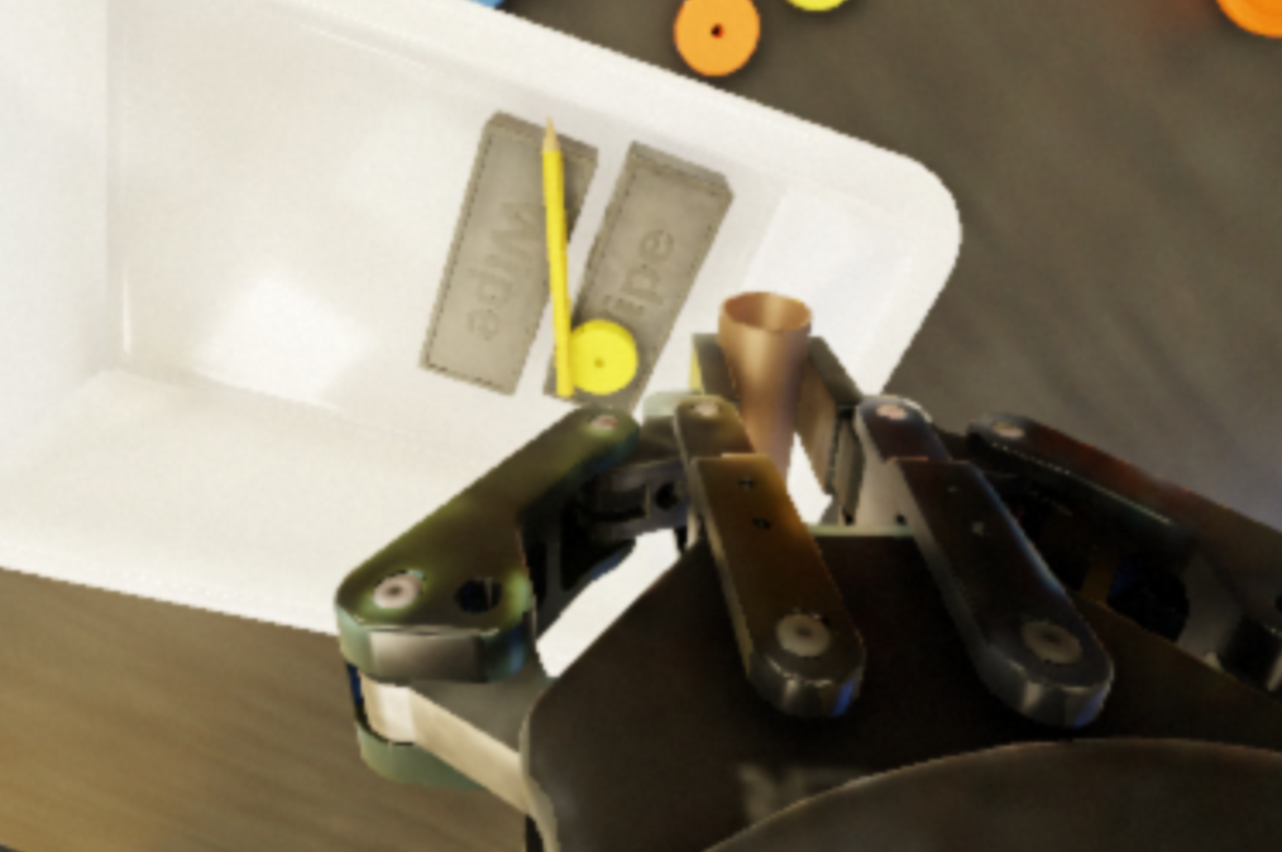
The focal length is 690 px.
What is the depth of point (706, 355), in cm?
15.4
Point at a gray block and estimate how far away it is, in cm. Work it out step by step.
Position in the image: (493, 221)
Edge pixels: (453, 239), (549, 266)
Apparent size = √((549 - 453)² + (266 - 239)²) = 100 px
Real size ≈ 4.3 cm
Depth = focal length × real size / apparent size = 690 × 4.3 / 100 = 29.7 cm
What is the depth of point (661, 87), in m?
0.206
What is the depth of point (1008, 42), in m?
0.298
